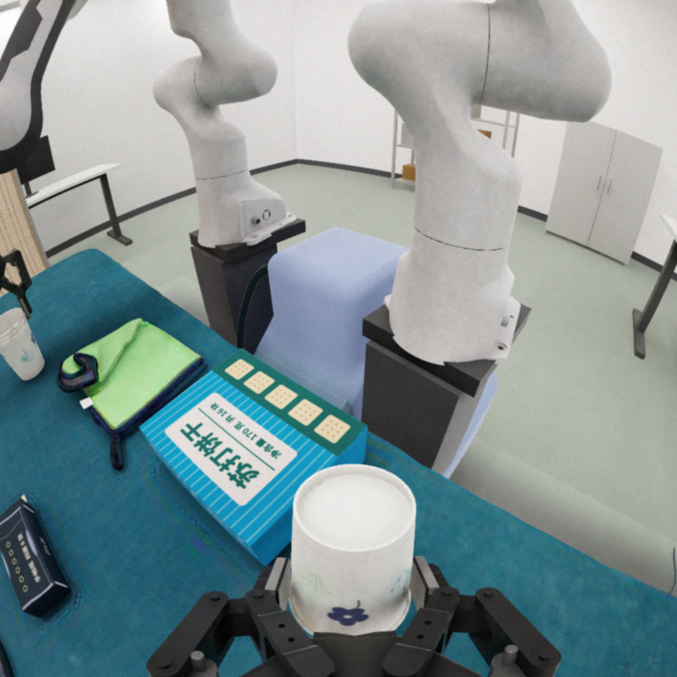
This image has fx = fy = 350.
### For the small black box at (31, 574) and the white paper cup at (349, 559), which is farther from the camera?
The small black box.

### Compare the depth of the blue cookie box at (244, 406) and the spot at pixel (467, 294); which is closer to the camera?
The blue cookie box at (244, 406).

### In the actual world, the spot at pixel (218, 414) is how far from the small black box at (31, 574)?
9.8 inches.

